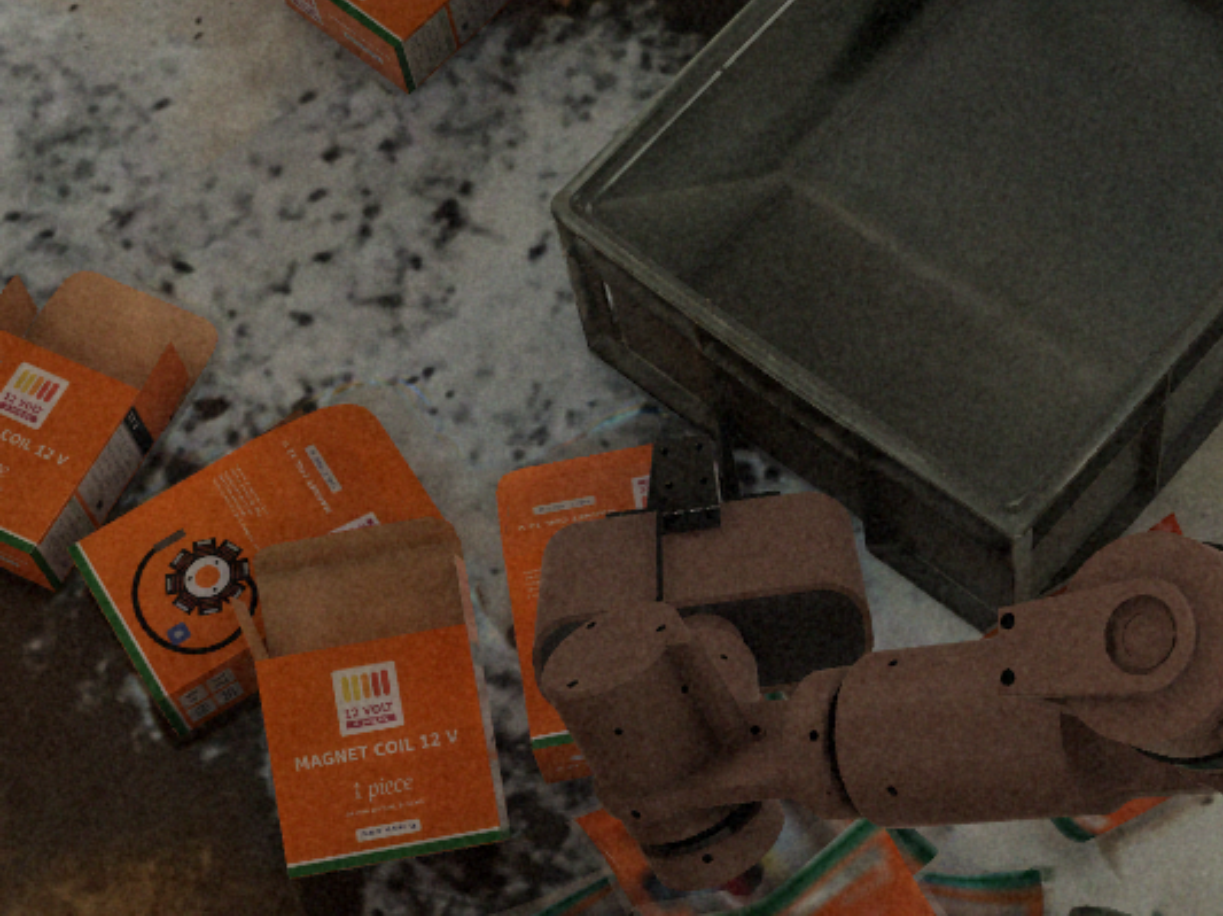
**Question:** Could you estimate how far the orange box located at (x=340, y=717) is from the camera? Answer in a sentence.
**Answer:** The orange box located at (x=340, y=717) sits 4.4 feet from the camera.

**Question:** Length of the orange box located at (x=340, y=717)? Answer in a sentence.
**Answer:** The span of the orange box located at (x=340, y=717) along its longest direction is 0.5 feet.

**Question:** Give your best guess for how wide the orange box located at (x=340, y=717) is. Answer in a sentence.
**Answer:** The real-world width of the orange box located at (x=340, y=717) is close to 0.4 feet.

